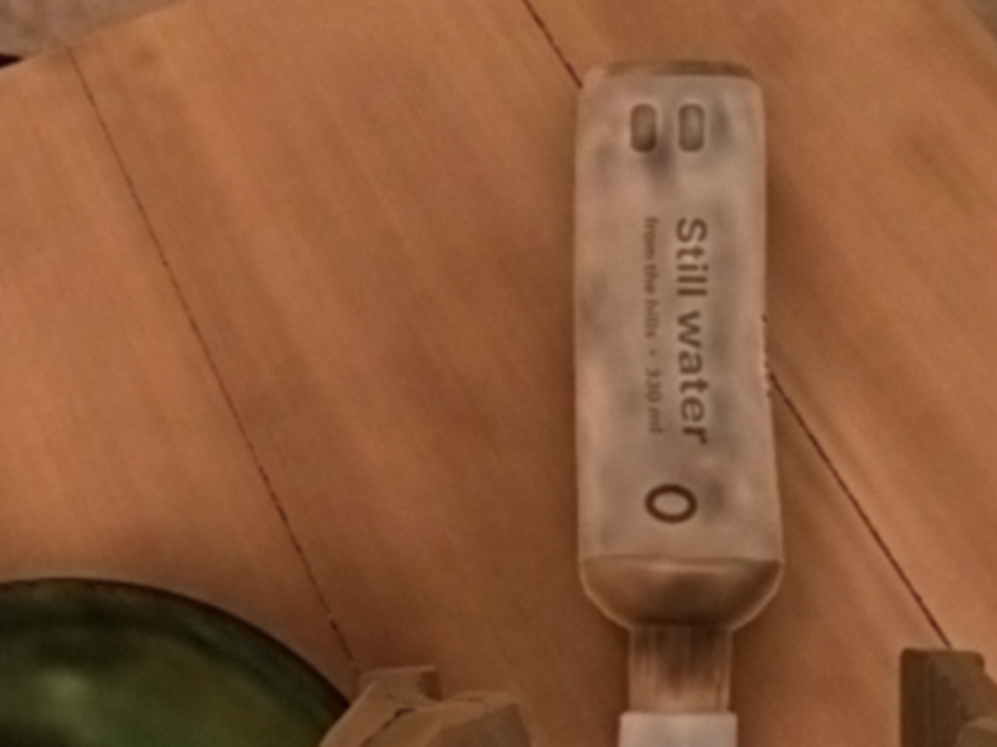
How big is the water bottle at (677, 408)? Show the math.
Actual span ~ 18.6 cm
Opposite edges: (670, 60), (684, 711)
Span in the image = sqrt((684 - 670)**2 + (711 - 60)**2) = 651 px
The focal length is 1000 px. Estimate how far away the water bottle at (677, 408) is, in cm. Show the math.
Distance = focal length * actual span / span in the image = 1000 * 18.6 / 651 = 28.6 cm
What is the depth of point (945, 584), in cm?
30.7
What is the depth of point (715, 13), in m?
0.380
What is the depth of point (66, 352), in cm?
31.8
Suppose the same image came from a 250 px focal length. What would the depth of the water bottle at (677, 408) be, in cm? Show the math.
Distance = focal length * actual span / span in the image = 250 * 18.6 / 651 = 7.1 cm
